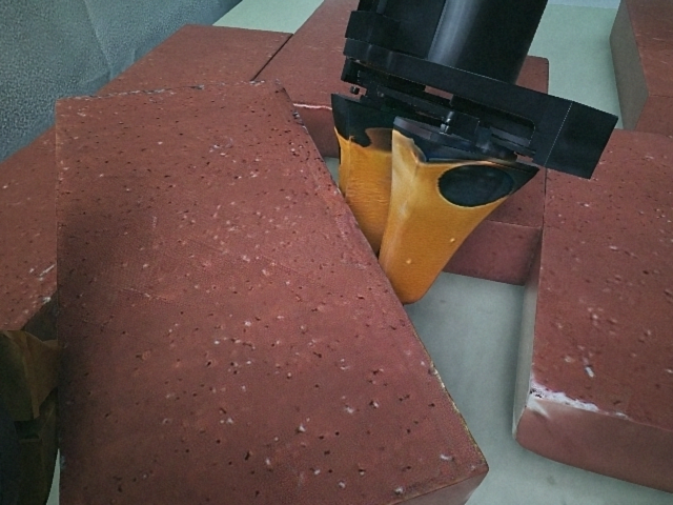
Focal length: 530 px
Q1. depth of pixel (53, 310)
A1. 11.1 inches

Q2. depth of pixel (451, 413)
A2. 6.8 inches

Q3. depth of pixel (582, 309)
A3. 10.3 inches

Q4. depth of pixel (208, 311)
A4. 7.6 inches

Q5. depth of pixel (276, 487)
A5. 6.0 inches

